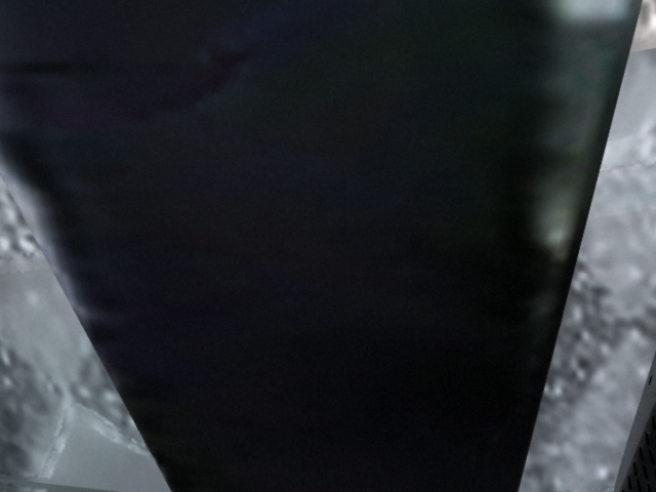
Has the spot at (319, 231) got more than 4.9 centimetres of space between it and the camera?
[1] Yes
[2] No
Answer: 1
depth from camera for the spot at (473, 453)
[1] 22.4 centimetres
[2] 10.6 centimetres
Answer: 2
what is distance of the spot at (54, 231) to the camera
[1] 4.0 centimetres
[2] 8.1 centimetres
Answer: 2
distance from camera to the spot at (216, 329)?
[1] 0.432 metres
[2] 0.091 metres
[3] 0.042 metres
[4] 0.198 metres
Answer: 2
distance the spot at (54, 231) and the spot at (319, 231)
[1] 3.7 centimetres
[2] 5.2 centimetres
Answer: 1
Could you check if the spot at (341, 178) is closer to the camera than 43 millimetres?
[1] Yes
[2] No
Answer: 2
